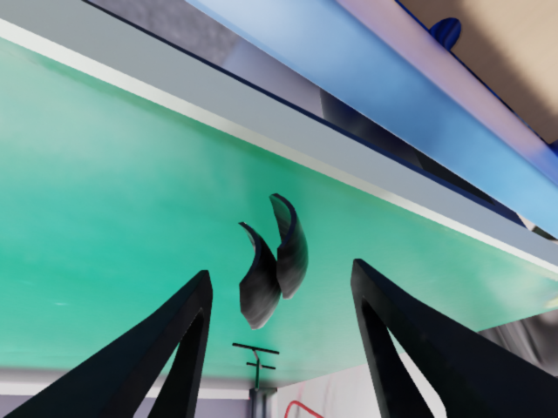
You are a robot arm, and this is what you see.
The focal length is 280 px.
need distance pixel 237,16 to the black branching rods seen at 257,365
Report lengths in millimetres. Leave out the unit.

362

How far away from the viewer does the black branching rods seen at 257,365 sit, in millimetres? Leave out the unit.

338

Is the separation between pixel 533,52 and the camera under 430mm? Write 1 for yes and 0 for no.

1

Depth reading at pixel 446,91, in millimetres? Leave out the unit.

86

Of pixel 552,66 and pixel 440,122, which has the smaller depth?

pixel 440,122

